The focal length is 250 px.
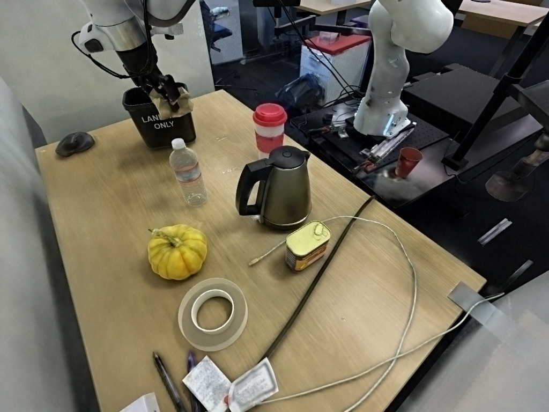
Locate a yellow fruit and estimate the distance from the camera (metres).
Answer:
(166,248), 0.532 metres

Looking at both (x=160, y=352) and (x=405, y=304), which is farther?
(x=405, y=304)

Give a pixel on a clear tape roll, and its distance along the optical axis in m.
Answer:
(198, 336), 0.456 m

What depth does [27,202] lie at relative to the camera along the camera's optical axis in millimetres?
833

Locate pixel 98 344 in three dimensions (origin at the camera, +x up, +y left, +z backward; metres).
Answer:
(-0.260, 0.331, -0.475)

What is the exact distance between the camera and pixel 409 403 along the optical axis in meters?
0.470

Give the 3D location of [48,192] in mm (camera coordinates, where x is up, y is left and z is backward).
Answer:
(40, 656, -732)

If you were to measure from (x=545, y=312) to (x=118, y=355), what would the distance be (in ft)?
2.203

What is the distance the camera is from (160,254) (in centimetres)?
52.2

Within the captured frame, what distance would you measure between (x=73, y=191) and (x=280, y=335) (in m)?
0.710

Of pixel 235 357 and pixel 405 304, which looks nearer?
pixel 235 357

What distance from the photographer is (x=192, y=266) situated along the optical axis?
20.81 inches

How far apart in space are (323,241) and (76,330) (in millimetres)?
715

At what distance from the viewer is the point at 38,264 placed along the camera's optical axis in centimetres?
69.1

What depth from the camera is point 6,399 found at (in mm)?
390

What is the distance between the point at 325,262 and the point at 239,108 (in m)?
0.762

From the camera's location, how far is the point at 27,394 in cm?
43.1

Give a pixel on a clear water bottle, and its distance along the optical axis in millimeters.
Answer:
[195,183], 634 millimeters

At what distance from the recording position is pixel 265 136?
27.78 inches

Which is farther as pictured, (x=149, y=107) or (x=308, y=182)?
(x=149, y=107)
